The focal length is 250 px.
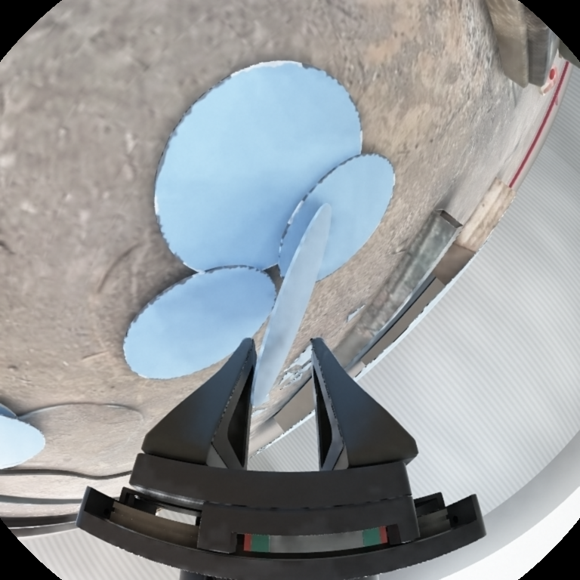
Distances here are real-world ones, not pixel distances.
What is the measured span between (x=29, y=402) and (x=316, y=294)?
0.26m

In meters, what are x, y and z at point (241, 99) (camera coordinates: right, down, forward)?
(-0.017, -0.068, 0.072)

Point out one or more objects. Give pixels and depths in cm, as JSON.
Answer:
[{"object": "square tube", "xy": [390, 303], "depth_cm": 40.4}, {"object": "dark grey power cord", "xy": [69, 472], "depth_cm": 17.4}, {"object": "light blue round metal disc", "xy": [289, 299], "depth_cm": 10.5}]

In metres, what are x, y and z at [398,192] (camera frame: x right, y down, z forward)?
(0.097, -0.087, 0.203)

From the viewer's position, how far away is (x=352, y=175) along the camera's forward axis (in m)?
0.14

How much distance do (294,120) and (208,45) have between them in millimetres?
49

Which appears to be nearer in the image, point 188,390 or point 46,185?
point 46,185

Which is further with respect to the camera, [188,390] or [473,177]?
[473,177]

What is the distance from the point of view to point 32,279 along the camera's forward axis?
63mm

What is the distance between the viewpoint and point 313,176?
12.4 centimetres

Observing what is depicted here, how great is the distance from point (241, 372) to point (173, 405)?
7.73 inches

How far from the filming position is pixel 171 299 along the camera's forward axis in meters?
0.12

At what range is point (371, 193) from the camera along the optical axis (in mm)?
169

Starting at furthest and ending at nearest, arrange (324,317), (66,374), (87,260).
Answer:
(324,317) → (66,374) → (87,260)

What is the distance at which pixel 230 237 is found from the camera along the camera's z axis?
0.12 m

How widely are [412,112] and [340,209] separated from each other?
9.1 cm

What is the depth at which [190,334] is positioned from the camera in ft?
0.51

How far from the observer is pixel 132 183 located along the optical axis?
7.2 centimetres
